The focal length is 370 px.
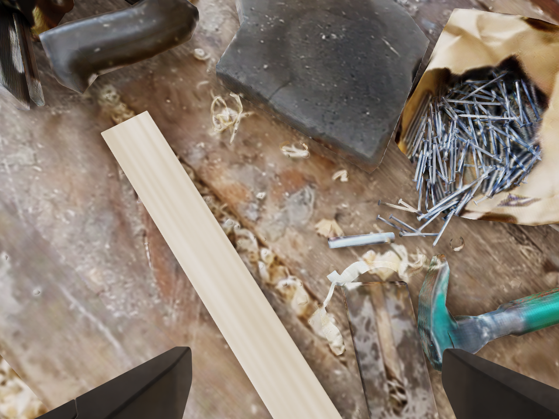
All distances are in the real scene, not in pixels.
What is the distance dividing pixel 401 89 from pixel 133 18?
0.635 ft

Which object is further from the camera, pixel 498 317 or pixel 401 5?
pixel 401 5

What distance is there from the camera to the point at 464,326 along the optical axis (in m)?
0.25

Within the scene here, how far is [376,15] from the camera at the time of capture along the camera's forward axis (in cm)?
29.2

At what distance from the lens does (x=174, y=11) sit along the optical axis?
0.25 meters

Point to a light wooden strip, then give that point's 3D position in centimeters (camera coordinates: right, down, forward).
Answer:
[252, 313], at (-1.7, 6.5, 23.1)

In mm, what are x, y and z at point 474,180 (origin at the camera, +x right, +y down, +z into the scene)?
(144, -21, 275)

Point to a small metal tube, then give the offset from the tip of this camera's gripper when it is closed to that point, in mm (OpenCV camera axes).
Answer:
[363,238], offset (50, -22, 163)

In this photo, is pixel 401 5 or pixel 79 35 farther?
pixel 401 5

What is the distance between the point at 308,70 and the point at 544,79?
0.568 ft

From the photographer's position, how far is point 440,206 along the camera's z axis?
27.7 cm

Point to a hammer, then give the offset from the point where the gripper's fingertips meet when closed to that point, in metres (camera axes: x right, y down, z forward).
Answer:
[433, 311], offset (0.092, 0.025, 0.146)

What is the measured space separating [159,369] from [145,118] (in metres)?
0.21

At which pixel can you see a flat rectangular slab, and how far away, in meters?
(388,313), 0.253 meters

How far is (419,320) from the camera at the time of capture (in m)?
0.26

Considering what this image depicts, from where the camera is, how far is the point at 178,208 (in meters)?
0.24

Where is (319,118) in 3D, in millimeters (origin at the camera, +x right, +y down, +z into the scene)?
(28, -64, 263)

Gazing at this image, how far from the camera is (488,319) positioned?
0.831 ft

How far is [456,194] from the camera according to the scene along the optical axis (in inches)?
10.80

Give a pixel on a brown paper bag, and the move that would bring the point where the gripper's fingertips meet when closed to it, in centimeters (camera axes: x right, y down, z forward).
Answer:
(462, 122), offset (13.3, -11.0, 18.9)

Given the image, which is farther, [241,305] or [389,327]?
[389,327]
